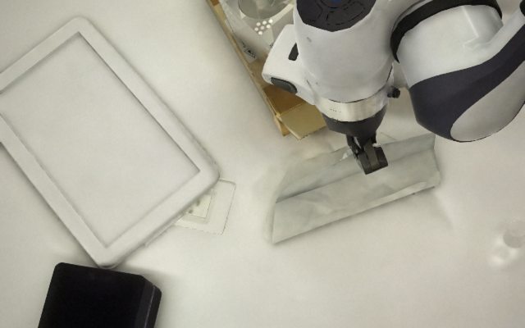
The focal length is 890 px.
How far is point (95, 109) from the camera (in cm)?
121.5
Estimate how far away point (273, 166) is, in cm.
115.6
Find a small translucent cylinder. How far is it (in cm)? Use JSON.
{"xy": [516, 226], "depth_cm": 104.6}
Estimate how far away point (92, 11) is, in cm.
128.0
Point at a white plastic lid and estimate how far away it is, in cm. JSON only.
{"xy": [111, 140], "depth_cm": 119.4}
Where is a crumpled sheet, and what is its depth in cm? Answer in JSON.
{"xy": [300, 202], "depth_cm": 111.2}
